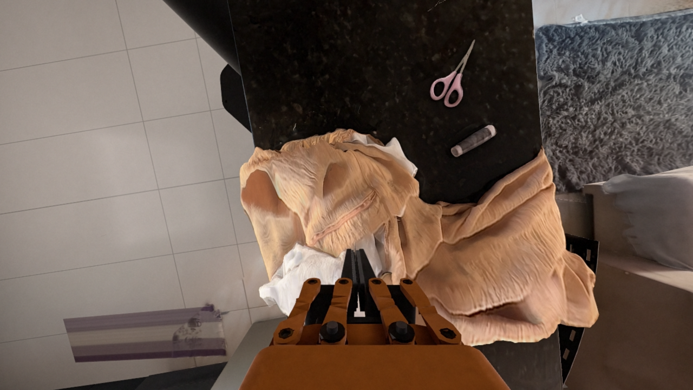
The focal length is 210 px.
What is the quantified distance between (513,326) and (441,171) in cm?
19.7

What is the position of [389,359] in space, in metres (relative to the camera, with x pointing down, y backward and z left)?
(0.054, -0.067, -0.014)

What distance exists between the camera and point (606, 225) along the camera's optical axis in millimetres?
1209

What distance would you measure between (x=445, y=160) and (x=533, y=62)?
0.551 feet

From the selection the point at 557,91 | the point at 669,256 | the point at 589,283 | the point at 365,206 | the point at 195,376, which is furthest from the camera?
the point at 195,376

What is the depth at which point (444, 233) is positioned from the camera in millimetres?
248

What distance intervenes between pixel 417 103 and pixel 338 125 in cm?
11.0

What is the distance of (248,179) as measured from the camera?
239 mm

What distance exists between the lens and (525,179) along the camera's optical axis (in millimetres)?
273

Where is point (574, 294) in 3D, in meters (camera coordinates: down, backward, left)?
(0.124, -0.256, -0.284)

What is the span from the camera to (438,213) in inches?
10.28

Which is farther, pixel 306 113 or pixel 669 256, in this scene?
pixel 669 256

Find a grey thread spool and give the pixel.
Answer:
(456, 151)

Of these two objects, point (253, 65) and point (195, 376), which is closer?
point (253, 65)

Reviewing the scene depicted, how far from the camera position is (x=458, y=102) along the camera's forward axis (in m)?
0.269

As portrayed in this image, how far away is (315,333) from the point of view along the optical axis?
9.0cm

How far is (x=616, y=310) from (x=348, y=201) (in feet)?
5.453

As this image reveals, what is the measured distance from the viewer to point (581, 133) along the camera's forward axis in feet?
4.328

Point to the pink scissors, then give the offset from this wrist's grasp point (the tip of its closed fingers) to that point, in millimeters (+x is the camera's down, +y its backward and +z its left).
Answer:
(446,82), offset (-208, -71, -121)
